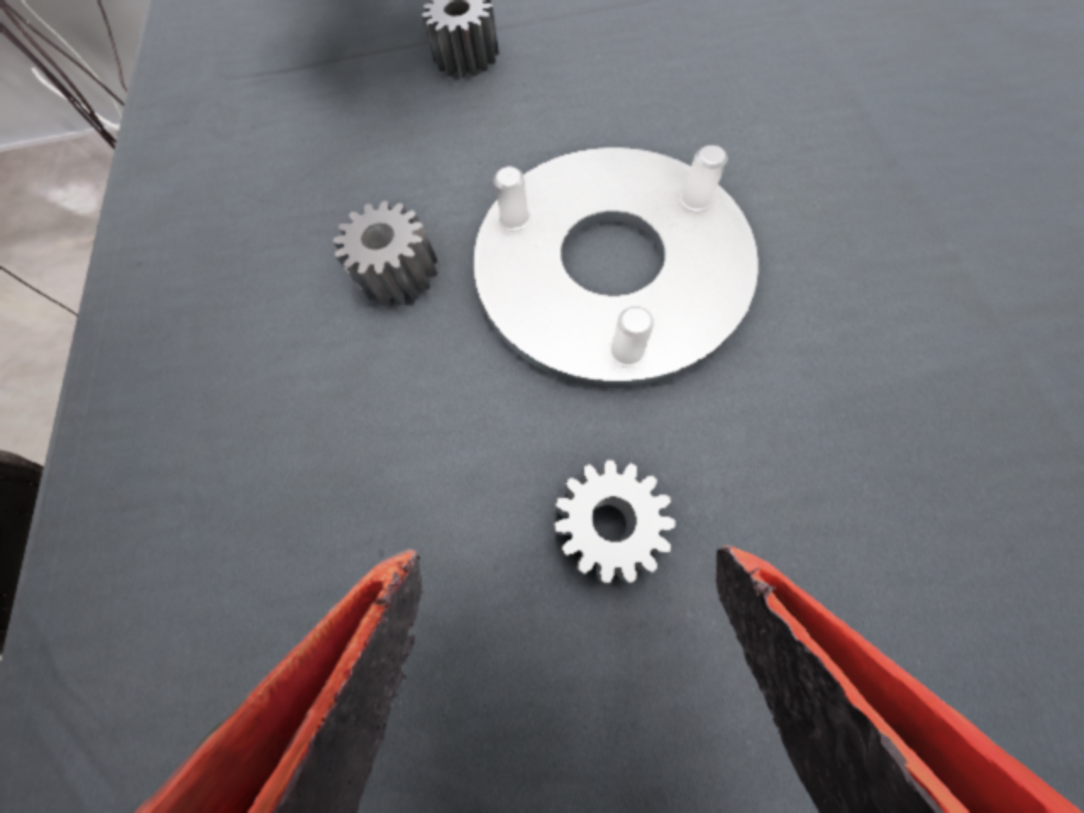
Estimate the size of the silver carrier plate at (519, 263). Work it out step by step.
True size ≈ 13.6 cm
Edge pixels: (474, 270), (758, 265)
Size in pixels = √((758 − 474)² + (270 − 265)²) = 284 px
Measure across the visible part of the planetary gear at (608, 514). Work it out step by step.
True size ≈ 4.1 cm
Edge pixels: (582, 480), (653, 572)
Size in pixels = √((653 − 582)² + (572 − 480)²) = 116 px
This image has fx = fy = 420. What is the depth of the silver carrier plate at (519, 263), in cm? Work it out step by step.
Distance from the camera = focal length × true size ÷ size in pixels = 420 × 13.6 ÷ 284 = 20.1 cm
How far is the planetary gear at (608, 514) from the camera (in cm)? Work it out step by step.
Distance from the camera = focal length × true size ÷ size in pixels = 420 × 4.1 ÷ 116 = 14.8 cm
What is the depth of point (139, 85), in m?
0.281
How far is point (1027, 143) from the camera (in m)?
0.224
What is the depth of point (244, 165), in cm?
25.1
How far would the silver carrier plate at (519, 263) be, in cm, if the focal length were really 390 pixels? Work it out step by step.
Distance from the camera = focal length × true size ÷ size in pixels = 390 × 13.6 ÷ 284 = 18.7 cm
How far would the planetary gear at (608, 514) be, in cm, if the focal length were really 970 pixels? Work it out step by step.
Distance from the camera = focal length × true size ÷ size in pixels = 970 × 4.1 ÷ 116 = 34.3 cm
